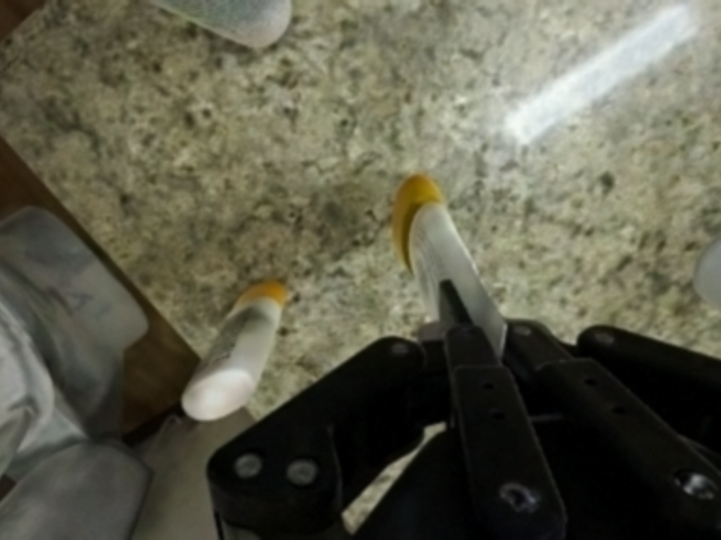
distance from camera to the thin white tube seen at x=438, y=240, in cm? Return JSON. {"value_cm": 19.0}
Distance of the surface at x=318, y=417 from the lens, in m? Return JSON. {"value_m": 0.096}
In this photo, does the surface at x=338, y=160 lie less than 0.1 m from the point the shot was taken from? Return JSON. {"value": false}
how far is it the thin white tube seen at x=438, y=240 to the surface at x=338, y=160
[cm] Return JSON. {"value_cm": 13.9}
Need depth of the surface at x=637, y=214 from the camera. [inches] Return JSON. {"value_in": 12.7}
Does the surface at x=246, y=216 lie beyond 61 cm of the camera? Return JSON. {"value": false}
